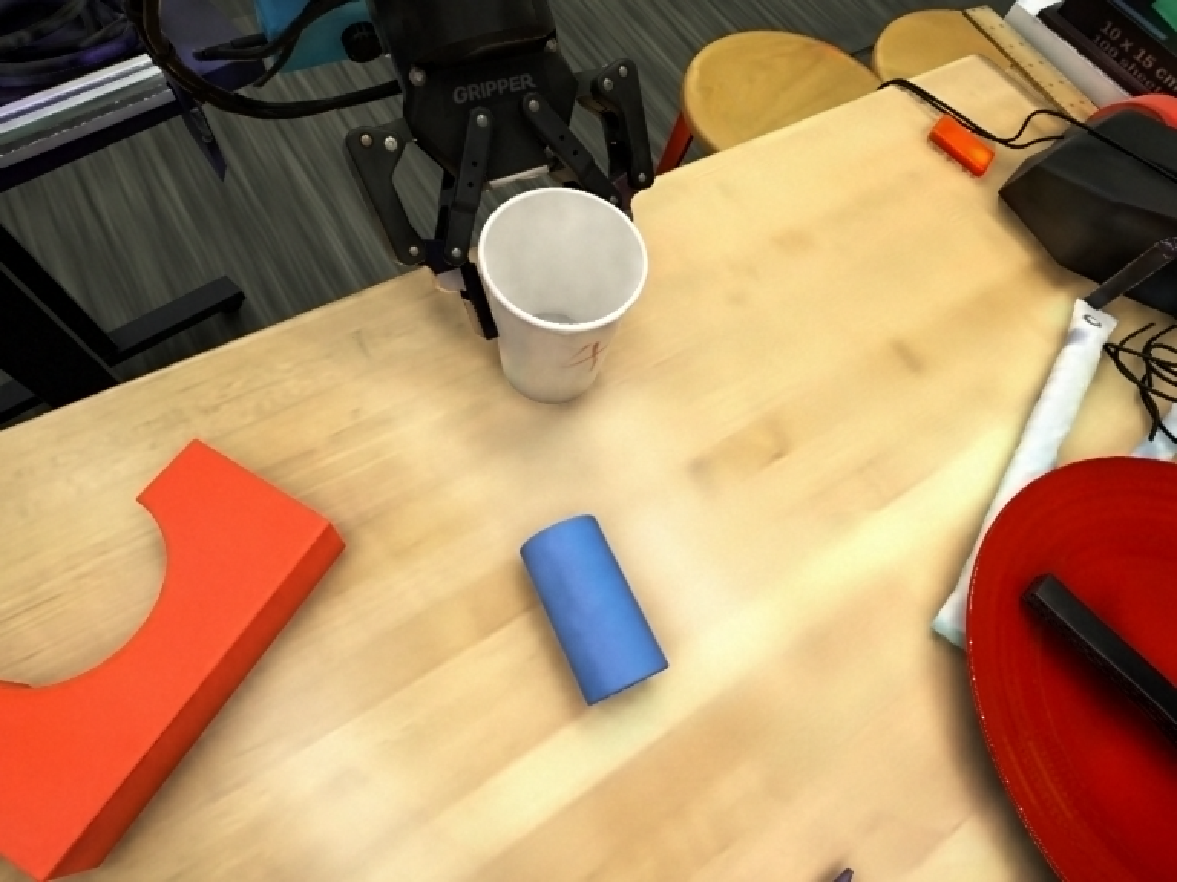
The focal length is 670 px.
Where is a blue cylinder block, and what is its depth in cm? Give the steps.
Location: (573, 588)
Opposite edges: (549, 526), (629, 687)
Size in the image = sqrt((629 - 549)**2 + (687 - 526)**2) = 180 px
True size ~ 7.6 cm
Distance from the camera = focal length * true size / size in the image = 670 * 7.6 / 180 = 28.3 cm
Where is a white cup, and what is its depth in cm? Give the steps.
Location: (529, 268)
Opposite edges: (547, 188), (591, 385)
Size in the image = sqrt((591 - 547)**2 + (385 - 188)**2) = 202 px
True size ~ 10.2 cm
Distance from the camera = focal length * true size / size in the image = 670 * 10.2 / 202 = 33.8 cm
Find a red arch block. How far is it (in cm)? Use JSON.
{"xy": [173, 679], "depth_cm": 25.5}
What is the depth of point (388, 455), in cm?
34.4
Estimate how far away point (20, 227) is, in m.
1.54
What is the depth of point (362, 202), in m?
1.69
